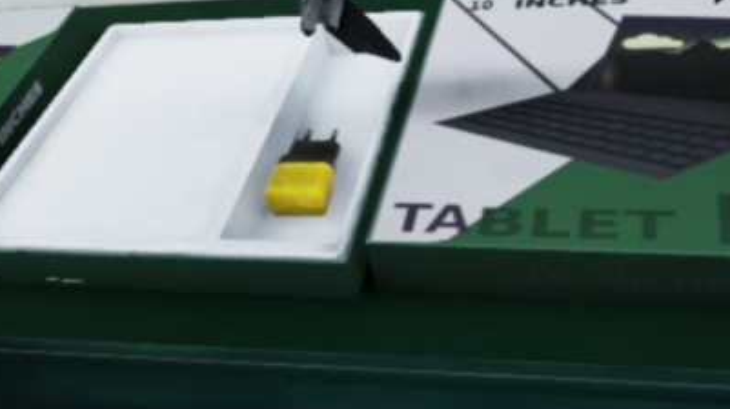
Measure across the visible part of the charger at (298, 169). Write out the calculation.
Actual span ≈ 4.0 cm
Edges: (276, 162), (336, 182)
Span in the image = sqrt((336 - 276)^2 + (182 - 162)^2) = 63 px
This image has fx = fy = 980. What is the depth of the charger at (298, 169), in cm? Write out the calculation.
Depth = focal length * actual span / span in the image = 980 * 4.0 / 63 = 62.2 cm
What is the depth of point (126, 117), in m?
0.699
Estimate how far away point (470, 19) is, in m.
0.688
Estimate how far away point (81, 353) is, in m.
0.540
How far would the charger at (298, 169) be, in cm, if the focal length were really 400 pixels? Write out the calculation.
Depth = focal length * actual span / span in the image = 400 * 4.0 / 63 = 25.4 cm
